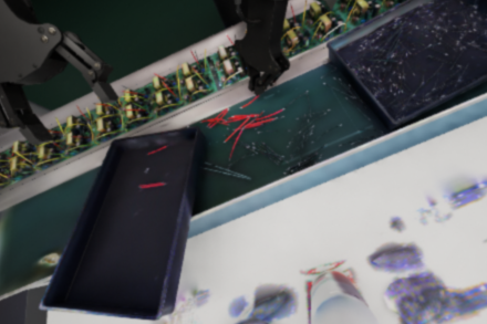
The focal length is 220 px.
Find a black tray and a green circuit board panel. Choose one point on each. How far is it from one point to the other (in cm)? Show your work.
Black tray: at (115, 253), depth ≈ 29.3 cm
Green circuit board panel: at (187, 85), depth ≈ 41.3 cm
Gap in the image plane ≈ 26.4 cm
Depth gap = 41.3 - 29.3 = 12.0 cm
Distance = √(gap in the image plane² + depth gap²) = √(26.4² + 12.0²) = 29.0 cm
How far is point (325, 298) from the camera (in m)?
0.218
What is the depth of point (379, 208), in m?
0.348
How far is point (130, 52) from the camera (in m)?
1.738
